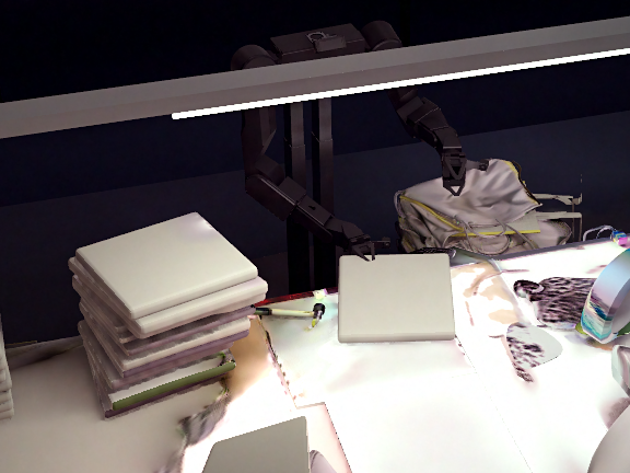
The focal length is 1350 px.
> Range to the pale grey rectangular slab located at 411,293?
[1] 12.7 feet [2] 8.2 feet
[1] 12.7 feet
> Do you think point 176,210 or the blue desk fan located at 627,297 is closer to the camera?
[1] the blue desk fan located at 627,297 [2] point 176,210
[1] the blue desk fan located at 627,297
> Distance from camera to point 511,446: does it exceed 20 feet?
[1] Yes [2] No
[2] No
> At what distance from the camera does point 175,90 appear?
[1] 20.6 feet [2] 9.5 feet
[2] 9.5 feet
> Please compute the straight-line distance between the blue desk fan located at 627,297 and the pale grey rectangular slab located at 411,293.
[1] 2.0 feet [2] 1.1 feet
[1] 2.0 feet
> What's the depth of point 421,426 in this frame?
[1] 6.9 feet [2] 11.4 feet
[2] 11.4 feet
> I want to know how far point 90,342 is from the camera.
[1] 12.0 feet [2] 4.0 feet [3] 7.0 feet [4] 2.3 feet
[1] 12.0 feet
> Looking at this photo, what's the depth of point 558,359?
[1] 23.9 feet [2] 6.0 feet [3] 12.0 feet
[3] 12.0 feet
